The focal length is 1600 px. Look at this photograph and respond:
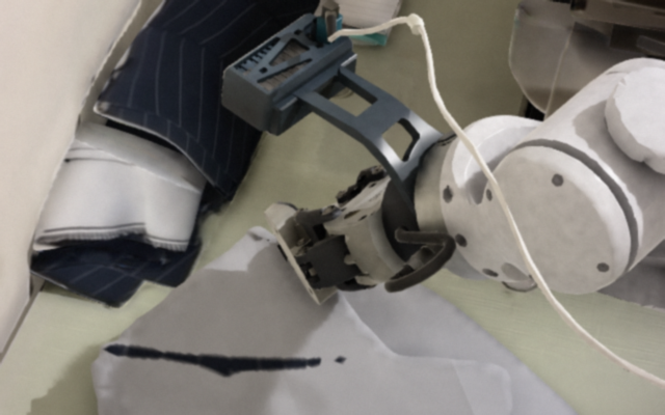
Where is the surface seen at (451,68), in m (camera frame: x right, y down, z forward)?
(0.085, -0.099, 1.143)

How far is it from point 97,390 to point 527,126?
29.5 cm

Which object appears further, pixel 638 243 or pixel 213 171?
pixel 213 171

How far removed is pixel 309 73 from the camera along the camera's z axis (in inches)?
31.74

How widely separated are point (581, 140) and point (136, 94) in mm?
404

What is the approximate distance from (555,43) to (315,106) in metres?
0.286

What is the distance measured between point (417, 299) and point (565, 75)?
0.557 ft

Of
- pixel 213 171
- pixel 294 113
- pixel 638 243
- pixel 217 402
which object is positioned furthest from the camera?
pixel 213 171

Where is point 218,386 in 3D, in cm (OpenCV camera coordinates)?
(-6.4, 10.1, 90.5)

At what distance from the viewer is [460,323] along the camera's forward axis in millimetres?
981

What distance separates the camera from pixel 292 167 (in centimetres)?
107.3

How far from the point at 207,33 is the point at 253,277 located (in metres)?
0.207

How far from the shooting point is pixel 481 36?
116.7 cm

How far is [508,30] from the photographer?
1.172 meters

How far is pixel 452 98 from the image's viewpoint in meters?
1.122

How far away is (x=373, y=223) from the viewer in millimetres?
815

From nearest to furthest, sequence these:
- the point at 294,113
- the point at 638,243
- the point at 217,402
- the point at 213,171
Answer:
1. the point at 638,243
2. the point at 294,113
3. the point at 217,402
4. the point at 213,171

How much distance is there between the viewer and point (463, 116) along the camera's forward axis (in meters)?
1.110

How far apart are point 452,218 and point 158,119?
0.312m

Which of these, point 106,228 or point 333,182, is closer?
point 106,228

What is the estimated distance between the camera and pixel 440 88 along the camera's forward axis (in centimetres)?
112.9

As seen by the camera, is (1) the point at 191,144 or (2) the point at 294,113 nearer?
(2) the point at 294,113

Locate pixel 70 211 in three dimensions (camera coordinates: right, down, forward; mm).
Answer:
(-162, 2, 990)
